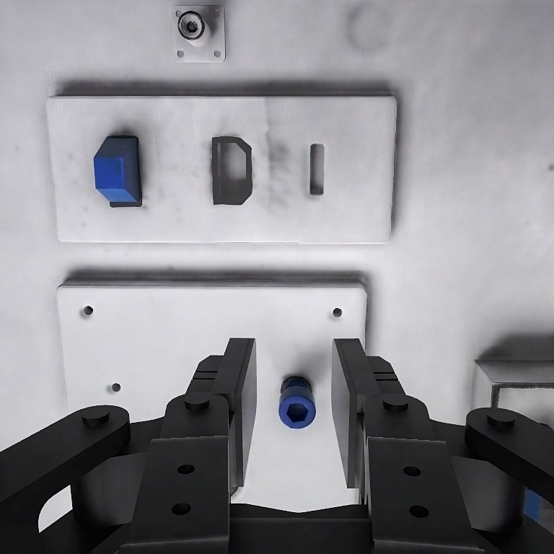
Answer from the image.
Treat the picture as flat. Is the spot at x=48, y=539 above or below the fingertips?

Below

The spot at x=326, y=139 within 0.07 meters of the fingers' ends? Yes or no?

No

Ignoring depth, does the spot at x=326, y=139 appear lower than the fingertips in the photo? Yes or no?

No

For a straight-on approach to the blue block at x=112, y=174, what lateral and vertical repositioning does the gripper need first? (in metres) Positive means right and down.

-0.057, -0.051

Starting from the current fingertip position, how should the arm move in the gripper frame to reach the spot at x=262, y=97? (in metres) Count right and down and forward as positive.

-0.010, -0.074, 0.059

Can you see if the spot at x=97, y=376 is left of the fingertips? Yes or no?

Yes

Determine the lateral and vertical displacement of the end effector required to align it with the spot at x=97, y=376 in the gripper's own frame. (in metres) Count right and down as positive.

-0.073, 0.025

